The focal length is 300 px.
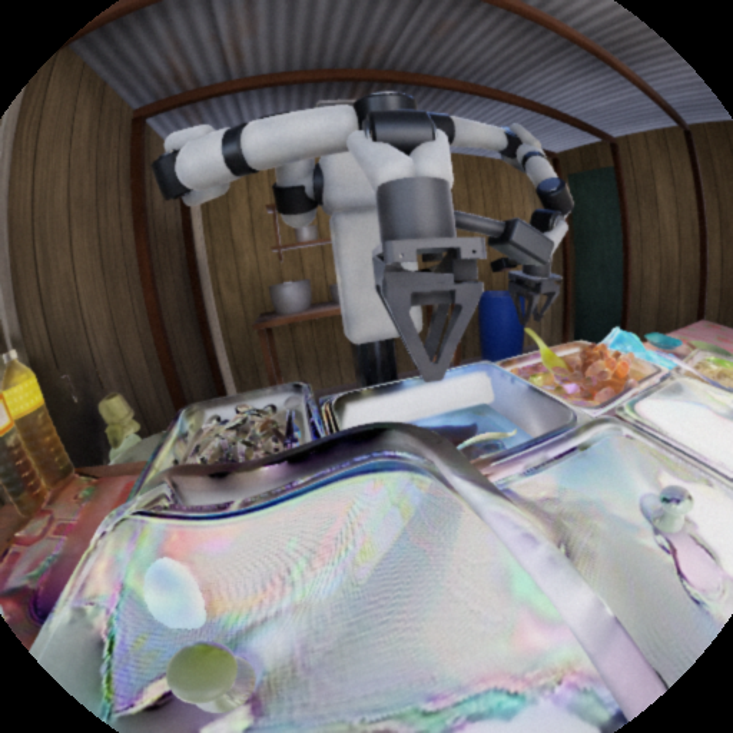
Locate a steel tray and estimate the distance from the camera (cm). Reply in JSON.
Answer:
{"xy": [576, 596], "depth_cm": 9.1}

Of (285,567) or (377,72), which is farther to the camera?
(377,72)

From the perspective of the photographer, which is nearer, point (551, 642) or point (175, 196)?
point (551, 642)

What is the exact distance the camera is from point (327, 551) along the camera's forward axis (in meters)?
0.15

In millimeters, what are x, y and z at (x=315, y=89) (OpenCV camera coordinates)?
(-283, -1544, 1186)

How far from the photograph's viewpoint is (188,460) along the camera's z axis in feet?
1.30

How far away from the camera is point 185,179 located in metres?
0.26

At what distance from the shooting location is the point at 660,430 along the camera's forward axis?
0.24m

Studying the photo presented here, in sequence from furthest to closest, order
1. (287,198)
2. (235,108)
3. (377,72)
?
(235,108), (377,72), (287,198)

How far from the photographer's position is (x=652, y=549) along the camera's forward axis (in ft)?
0.39

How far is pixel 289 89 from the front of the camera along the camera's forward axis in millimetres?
1137

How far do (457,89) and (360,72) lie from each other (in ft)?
1.86

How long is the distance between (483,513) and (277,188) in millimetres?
624

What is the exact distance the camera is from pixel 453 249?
0.612 feet

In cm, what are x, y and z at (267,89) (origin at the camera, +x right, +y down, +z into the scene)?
(-53.0, -147.7, 108.5)

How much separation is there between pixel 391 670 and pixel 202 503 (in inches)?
9.51

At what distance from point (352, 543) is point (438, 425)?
341 mm

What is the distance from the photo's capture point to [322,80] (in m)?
1.03
